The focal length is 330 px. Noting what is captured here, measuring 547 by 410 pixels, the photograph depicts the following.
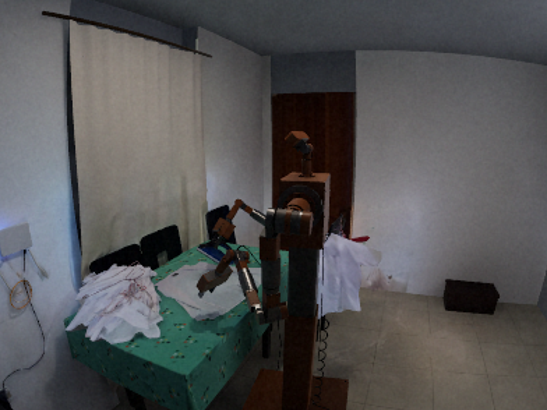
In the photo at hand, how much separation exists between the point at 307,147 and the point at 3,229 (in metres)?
1.346

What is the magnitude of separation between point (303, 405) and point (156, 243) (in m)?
1.373

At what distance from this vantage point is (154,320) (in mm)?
1431

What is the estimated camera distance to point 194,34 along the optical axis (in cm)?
236.2

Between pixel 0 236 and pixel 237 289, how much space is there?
1259mm

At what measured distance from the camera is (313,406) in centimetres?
159.2

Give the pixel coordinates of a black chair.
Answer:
[150,254]

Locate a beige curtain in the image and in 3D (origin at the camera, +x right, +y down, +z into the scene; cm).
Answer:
[122, 168], at (-87.9, -22.1, 179.5)

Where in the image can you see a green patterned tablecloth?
(189, 364)

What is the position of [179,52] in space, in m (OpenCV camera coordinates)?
(-0.673, -1.119, 2.186)

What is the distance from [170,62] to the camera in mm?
2139

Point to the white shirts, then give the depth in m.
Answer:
[124, 286], 1.450 m

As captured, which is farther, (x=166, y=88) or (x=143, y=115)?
(x=166, y=88)

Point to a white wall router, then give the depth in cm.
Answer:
(11, 243), 113.8 cm

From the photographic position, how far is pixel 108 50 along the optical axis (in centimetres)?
156.5

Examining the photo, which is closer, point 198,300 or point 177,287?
point 198,300

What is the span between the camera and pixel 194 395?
1.143m

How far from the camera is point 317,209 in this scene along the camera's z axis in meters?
1.180

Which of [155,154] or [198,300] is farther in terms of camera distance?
[155,154]

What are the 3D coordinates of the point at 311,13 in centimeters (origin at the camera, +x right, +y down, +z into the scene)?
(28.8, -138.3, 212.3)

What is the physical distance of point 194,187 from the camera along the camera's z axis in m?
2.486

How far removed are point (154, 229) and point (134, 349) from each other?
1.051 metres
